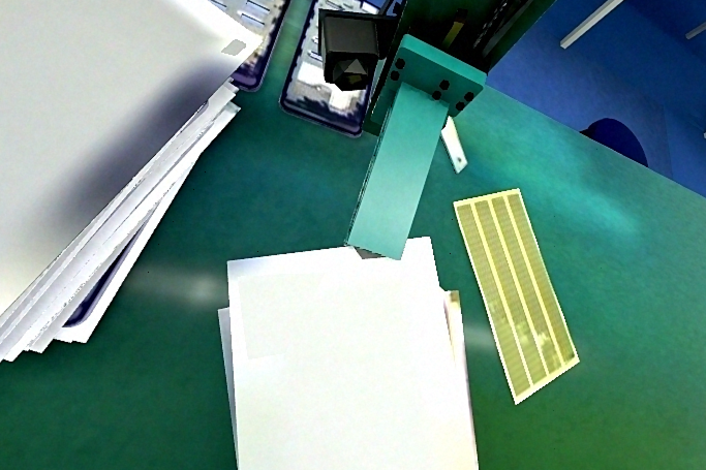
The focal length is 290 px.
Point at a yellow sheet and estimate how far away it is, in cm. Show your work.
Position in the image: (542, 348)
Edge pixels: (484, 195), (547, 382)
Span in pixels = √((547 - 484)² + (382 - 195)²) = 197 px
Physical span ≈ 20.1 cm
Distance = focal length × physical span / span in pixels = 290 × 20.1 / 197 = 29.6 cm
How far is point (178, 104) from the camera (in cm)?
14.3
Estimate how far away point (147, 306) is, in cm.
19.0
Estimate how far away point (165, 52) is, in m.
0.146
